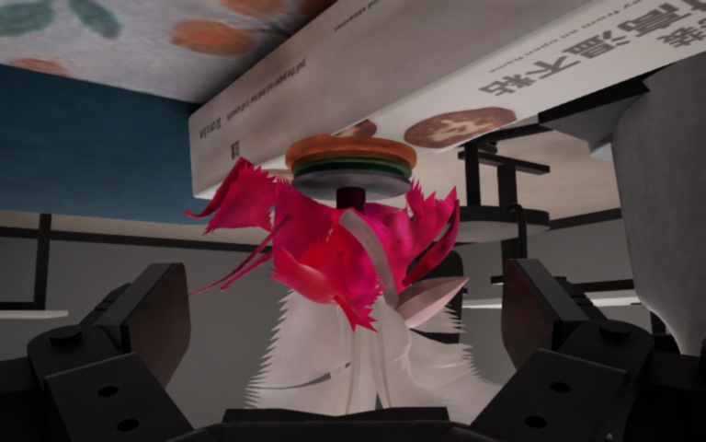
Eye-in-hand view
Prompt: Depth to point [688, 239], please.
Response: about 22.7 centimetres

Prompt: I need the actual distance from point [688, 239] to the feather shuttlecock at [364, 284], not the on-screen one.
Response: about 12.2 centimetres

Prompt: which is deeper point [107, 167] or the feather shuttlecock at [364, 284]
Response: point [107, 167]

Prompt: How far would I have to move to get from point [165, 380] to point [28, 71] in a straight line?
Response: about 18.5 centimetres

